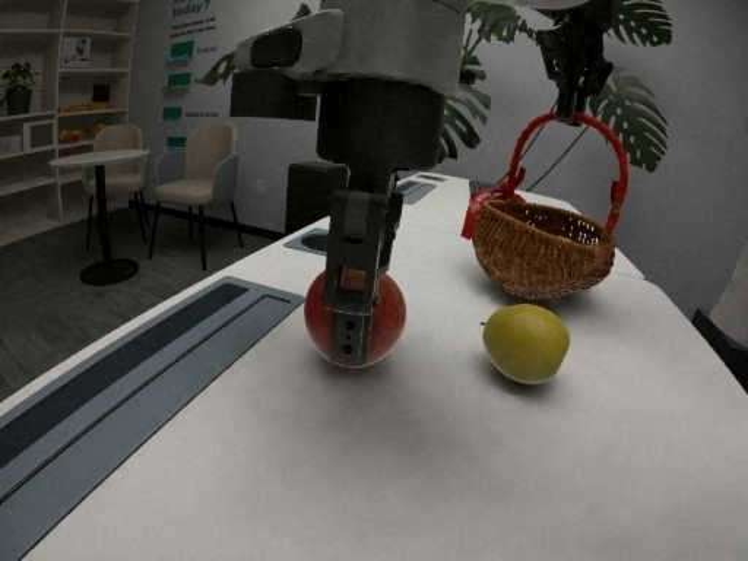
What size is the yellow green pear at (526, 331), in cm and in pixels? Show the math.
Physical size ~ 5.6 cm
Edge pixels: (505, 375), (539, 306)
Size in the image = sqrt((539 - 505)**2 + (375 - 306)**2) = 77 px
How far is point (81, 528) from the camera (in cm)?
11.6
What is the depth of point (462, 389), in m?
0.262
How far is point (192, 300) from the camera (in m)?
0.326
